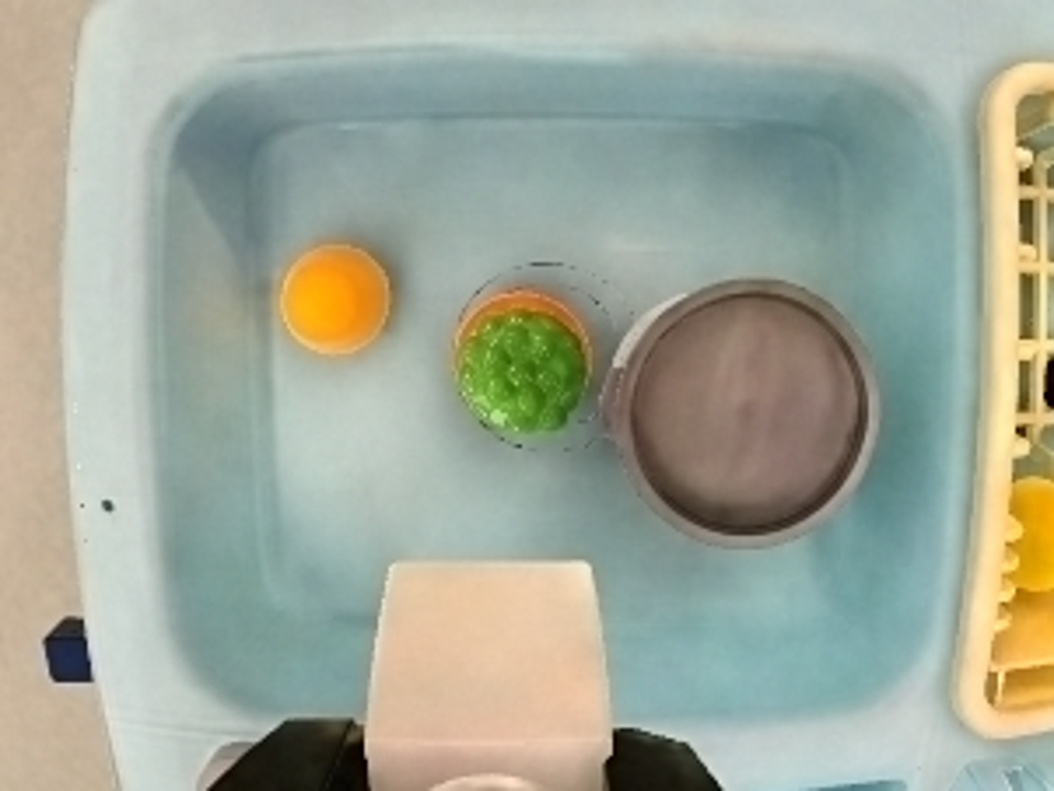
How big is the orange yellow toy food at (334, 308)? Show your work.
Physical size ~ 3.1 cm
Edge pixels: (334, 245), (334, 353)
Size in pixels = 353 - 245 = 108 px
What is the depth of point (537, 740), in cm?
9.1
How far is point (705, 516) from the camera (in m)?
0.20
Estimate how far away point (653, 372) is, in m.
0.20
